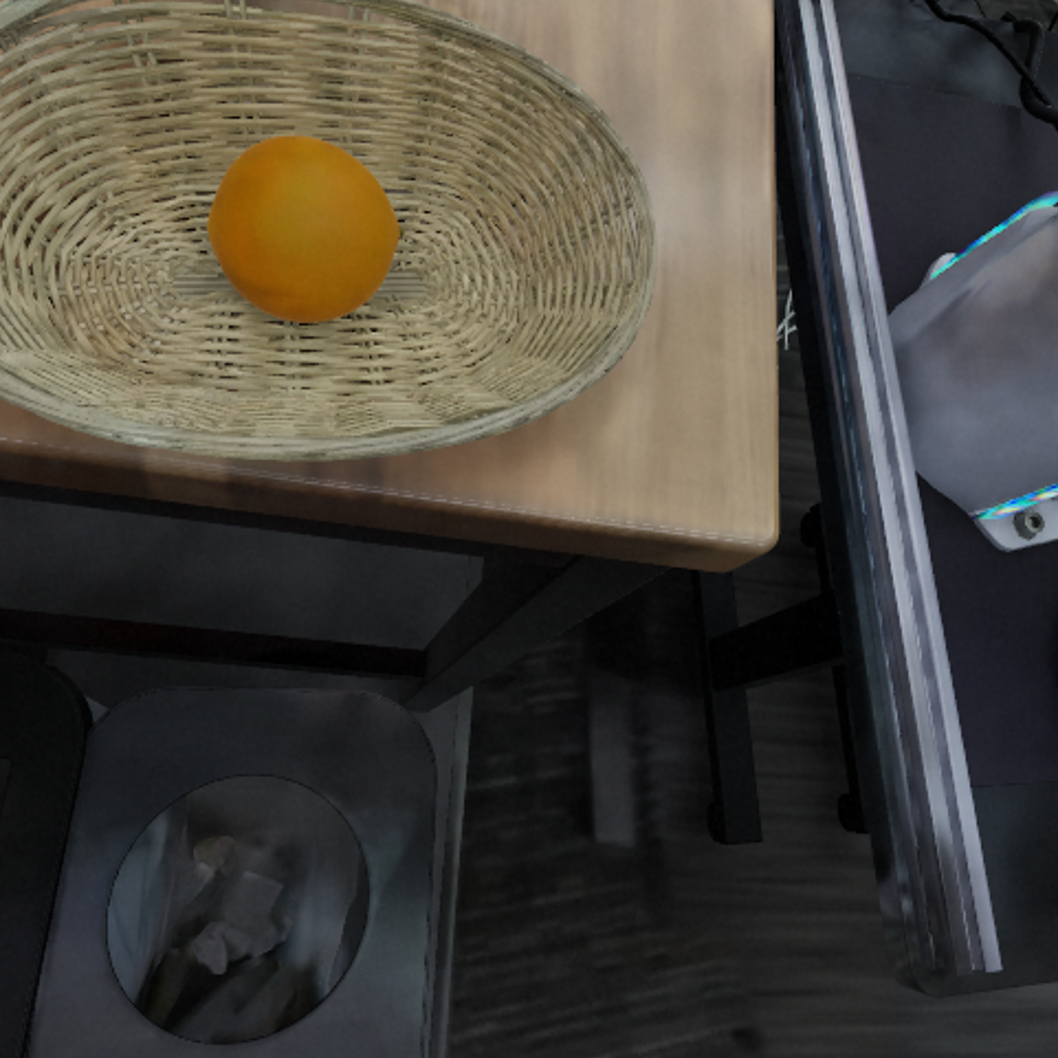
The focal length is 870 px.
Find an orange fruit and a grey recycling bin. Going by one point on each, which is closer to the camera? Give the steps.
Orange fruit: at (322, 262), depth ≈ 26.8 cm
Grey recycling bin: at (225, 1032), depth ≈ 87.6 cm
Compare the depths: 26.8 < 87.6
Closer to the camera: orange fruit
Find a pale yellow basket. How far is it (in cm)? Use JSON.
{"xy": [14, 361], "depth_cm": 24.9}
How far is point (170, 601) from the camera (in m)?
1.23
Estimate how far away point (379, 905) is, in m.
0.69
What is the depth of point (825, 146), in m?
0.50
